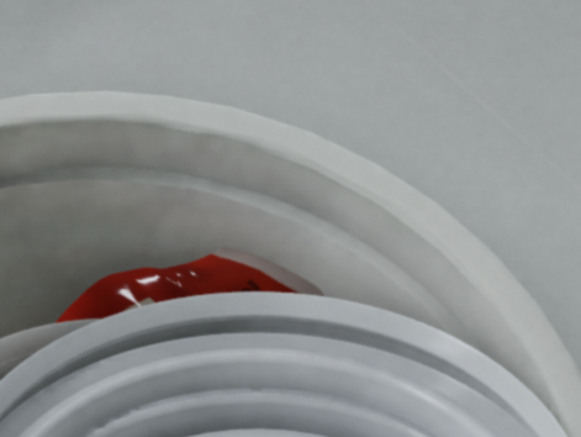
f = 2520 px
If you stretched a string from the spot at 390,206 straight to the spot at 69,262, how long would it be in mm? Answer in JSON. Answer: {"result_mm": 58}
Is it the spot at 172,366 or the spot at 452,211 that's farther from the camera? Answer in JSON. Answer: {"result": "spot at 452,211"}
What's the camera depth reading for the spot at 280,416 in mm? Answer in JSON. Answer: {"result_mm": 391}
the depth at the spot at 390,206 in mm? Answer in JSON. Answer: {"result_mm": 390}
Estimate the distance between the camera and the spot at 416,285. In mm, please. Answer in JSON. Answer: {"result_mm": 396}
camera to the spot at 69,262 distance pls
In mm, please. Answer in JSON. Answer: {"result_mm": 414}
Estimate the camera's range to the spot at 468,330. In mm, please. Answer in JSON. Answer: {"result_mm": 391}
